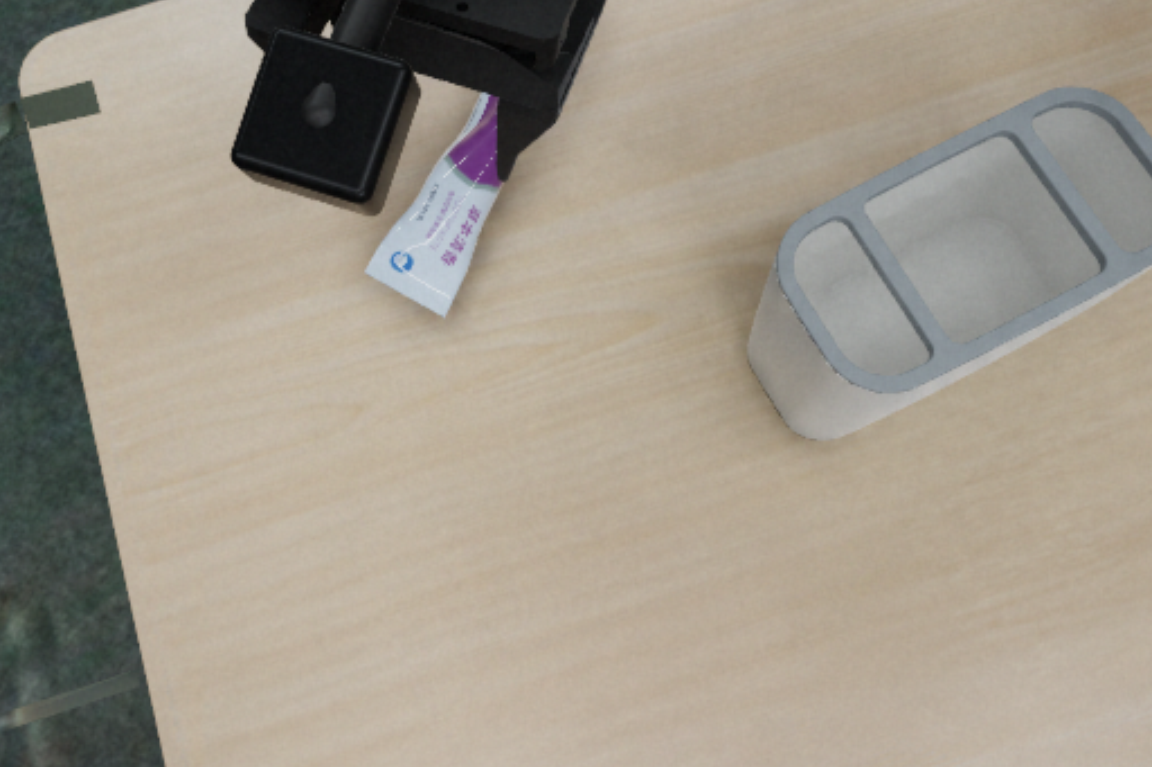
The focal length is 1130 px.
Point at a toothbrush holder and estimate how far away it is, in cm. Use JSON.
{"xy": [961, 228], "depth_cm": 54.0}
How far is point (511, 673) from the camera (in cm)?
49.9
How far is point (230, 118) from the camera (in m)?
0.585
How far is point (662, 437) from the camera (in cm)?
52.4
